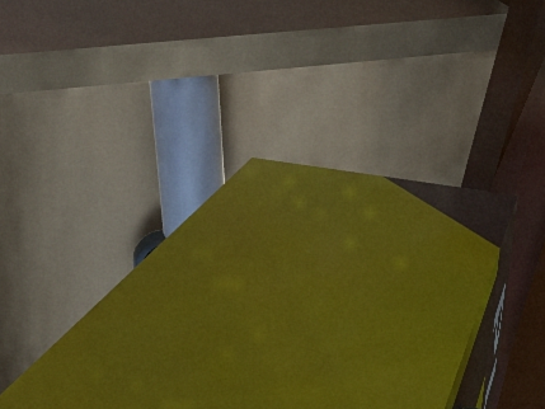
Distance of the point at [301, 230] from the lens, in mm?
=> 189 millimeters
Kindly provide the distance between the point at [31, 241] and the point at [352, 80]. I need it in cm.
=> 14.6 centimeters
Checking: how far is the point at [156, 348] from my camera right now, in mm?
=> 150 millimeters
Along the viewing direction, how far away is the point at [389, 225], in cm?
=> 19.3 centimeters
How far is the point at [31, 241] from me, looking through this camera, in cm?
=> 42.7 centimeters
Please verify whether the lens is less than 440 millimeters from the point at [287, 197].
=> yes
